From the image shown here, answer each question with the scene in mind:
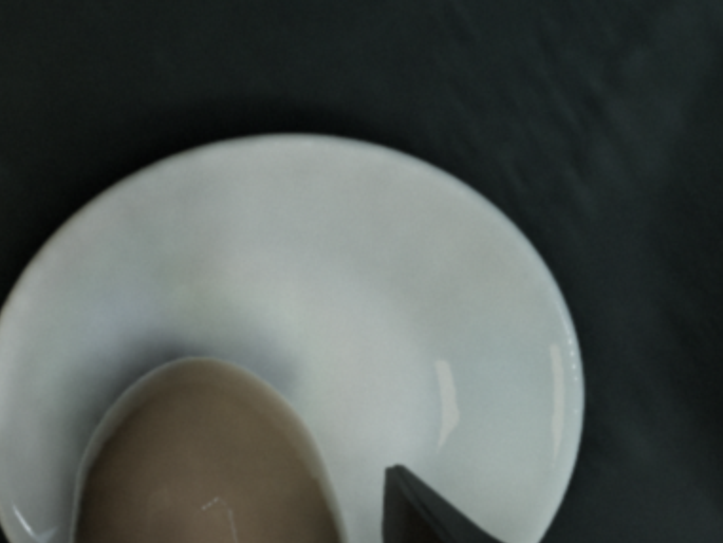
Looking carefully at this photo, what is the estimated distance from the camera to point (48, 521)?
181 mm

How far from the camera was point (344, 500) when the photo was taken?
197 millimetres

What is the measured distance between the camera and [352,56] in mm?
177

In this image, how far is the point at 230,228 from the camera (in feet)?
0.57

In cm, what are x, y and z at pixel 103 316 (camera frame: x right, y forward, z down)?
(-4.2, 17.5, 0.7)

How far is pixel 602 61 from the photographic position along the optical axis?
18.5 cm

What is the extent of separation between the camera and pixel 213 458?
0.15 meters

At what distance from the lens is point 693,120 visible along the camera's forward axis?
0.19 m

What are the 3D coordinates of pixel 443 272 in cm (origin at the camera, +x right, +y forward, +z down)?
(1.2, 18.3, 0.0)

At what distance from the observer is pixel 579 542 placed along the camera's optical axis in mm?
212

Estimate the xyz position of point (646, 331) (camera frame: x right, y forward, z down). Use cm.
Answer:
(4.7, 20.1, 1.1)

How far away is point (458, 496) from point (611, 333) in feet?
0.12

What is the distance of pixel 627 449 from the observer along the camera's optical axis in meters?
0.21
